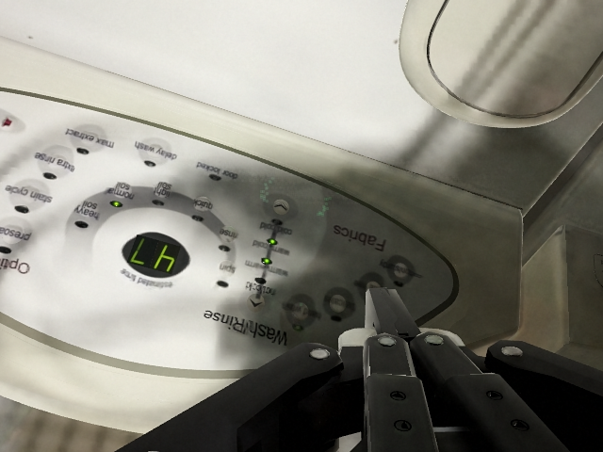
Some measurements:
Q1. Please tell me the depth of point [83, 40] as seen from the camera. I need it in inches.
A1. 10.9 inches

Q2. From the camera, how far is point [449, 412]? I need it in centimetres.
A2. 9.9 centimetres

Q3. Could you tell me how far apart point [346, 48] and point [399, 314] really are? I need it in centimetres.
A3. 18.1 centimetres

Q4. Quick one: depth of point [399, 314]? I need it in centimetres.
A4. 14.3 centimetres

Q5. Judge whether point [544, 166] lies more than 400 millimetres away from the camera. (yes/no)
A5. no

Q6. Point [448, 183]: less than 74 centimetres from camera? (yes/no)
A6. yes

